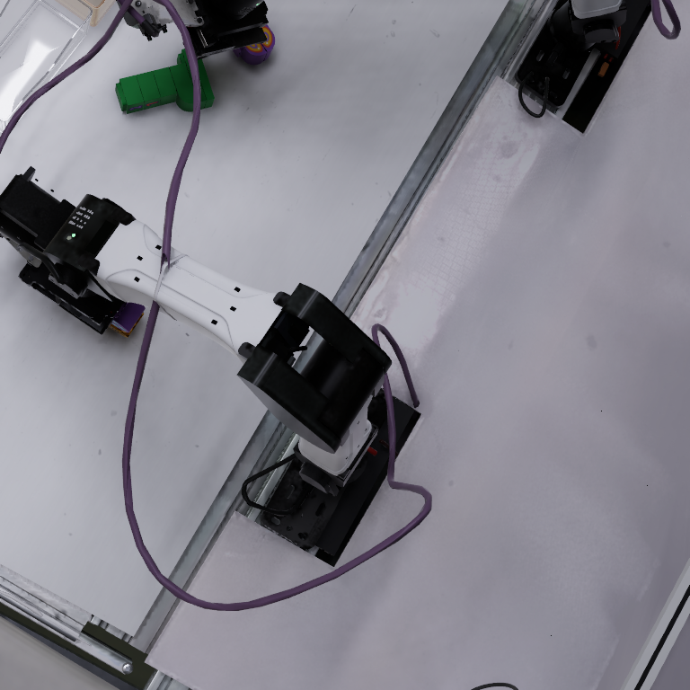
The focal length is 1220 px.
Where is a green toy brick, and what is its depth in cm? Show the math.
Position in the image: (181, 75)
Opposite edges: (178, 64), (187, 112)
Apparent size = sqrt((187 - 178)^2 + (112 - 64)^2) = 49 px
Physical size ≈ 5.5 cm
Distance from the camera = focal length * physical size / apparent size = 1220 * 5.5 / 49 = 136.9 cm
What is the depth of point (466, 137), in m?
1.47
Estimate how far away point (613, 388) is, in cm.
146.9
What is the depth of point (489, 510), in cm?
141.8
